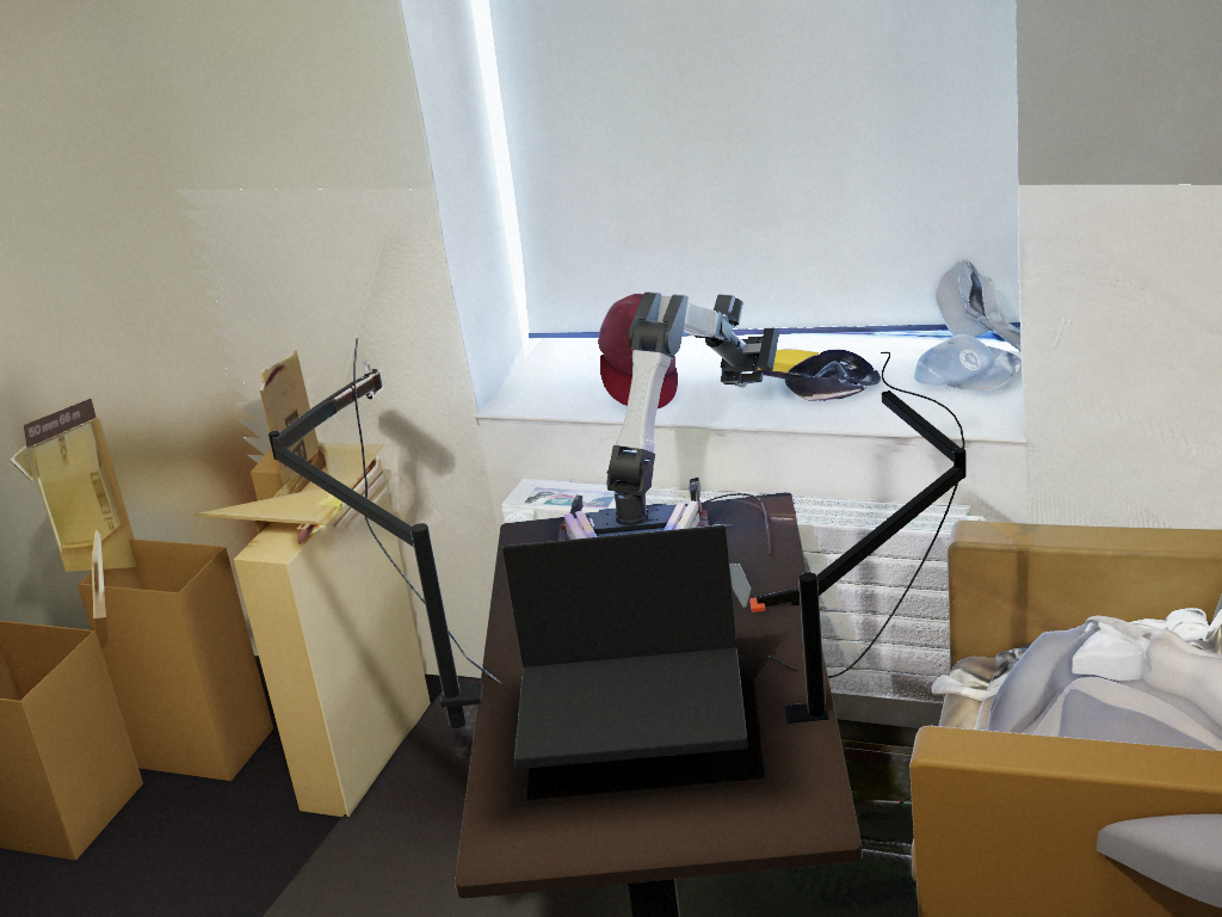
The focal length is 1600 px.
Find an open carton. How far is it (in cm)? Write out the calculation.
Pixel: (128, 596)
Edges: (76, 404), (233, 778)
Size in the image = √((233 - 76)² + (778 - 404)²) = 406 px
Actual size ≈ 97.0 cm
Depth = focal length × actual size / size in the image = 1600 × 97.0 / 406 = 382.3 cm
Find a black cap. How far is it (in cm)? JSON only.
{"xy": [813, 382], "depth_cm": 358.8}
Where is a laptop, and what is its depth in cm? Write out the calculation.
Pixel: (612, 622)
Edges: (612, 535), (631, 759)
Size in the image = √((631 - 612)² + (759 - 535)²) = 225 px
Actual size ≈ 35.7 cm
Depth = focal length × actual size / size in the image = 1600 × 35.7 / 225 = 253.9 cm
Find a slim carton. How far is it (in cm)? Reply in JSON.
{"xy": [325, 622], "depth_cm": 355.5}
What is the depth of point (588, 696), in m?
2.586
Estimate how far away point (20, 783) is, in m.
3.628
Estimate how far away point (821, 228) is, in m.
3.693
